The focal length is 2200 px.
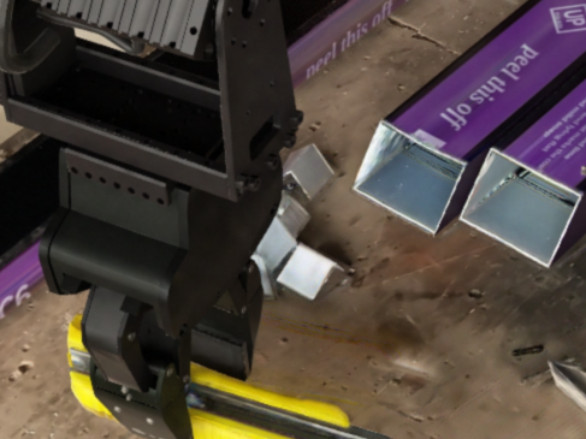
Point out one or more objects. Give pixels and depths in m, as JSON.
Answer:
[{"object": "short angle scrap", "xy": [315, 171], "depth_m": 1.031}, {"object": "small metal scrap", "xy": [576, 381], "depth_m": 0.918}]

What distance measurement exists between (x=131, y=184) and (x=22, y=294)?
0.768 ft

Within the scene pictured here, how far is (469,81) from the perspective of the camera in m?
1.04

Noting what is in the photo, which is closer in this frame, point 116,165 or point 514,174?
point 116,165

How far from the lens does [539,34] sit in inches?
41.76

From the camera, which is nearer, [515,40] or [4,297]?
[4,297]

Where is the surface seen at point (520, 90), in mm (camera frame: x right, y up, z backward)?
(107, 61, -1032)

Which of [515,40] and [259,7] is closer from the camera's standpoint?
[259,7]

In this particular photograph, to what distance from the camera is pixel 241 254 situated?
2.677ft

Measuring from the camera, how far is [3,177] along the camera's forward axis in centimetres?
101.3

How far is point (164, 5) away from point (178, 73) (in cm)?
8.3

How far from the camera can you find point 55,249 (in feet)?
2.60

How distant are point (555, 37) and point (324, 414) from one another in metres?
0.28

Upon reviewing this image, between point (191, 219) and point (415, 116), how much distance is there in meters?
0.27

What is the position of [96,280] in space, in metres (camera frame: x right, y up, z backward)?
(-0.070, -0.022, -0.789)

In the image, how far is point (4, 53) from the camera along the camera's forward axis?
725 millimetres

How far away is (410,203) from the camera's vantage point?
1.02 m

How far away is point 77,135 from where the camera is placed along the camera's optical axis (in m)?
0.77
